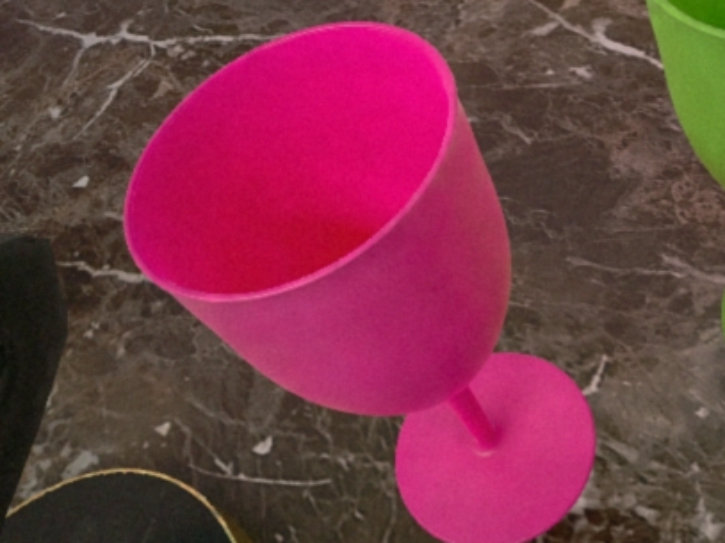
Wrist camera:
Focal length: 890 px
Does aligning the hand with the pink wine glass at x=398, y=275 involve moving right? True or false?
False
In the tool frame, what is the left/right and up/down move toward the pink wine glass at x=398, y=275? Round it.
1 cm to the left, then 4 cm down
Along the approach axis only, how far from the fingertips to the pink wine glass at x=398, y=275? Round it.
7 cm
